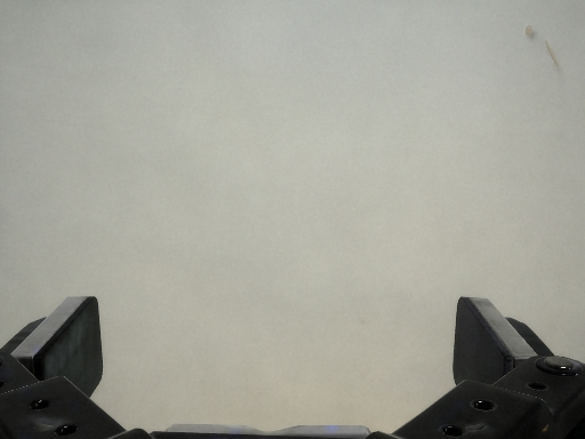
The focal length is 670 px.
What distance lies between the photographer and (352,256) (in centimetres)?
27.4

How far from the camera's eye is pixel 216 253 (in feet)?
0.883

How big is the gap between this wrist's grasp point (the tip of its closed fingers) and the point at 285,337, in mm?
108

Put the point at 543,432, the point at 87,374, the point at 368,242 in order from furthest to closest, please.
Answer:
the point at 368,242 > the point at 87,374 > the point at 543,432

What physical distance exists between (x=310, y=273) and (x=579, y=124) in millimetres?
123

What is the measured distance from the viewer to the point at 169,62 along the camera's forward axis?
0.251 m

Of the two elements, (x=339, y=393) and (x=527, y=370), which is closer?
(x=527, y=370)

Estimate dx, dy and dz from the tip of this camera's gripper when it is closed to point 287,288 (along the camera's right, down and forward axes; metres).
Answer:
(0.002, 0.003, 0.100)

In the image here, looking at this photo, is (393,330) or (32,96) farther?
(393,330)

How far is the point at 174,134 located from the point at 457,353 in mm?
145

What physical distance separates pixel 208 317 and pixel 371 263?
0.070 m

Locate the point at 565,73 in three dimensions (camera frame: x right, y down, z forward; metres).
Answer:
(0.107, -0.057, 0.263)

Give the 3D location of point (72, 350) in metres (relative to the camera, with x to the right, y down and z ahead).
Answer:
(-0.046, 0.028, 0.141)

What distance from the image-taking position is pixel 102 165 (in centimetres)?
25.8

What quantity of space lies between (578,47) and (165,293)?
0.622 ft

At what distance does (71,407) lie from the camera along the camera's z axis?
0.091 meters

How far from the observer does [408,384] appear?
0.288m

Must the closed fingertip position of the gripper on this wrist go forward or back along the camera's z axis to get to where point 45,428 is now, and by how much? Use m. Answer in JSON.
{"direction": "back", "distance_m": 0.089}

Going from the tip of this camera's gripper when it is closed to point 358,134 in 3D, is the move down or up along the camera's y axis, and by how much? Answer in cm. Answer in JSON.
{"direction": "up", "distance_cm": 5.9}

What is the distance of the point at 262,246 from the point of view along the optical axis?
27.0 cm

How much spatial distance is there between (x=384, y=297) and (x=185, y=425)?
18.6 cm

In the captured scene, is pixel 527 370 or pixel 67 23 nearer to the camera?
pixel 527 370

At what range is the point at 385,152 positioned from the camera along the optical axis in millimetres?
265

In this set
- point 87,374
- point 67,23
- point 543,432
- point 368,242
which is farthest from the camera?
point 368,242

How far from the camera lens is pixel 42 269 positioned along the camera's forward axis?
266 mm

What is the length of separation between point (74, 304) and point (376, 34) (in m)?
0.158

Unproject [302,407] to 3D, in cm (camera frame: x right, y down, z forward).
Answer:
(0.4, 8.0, 28.7)
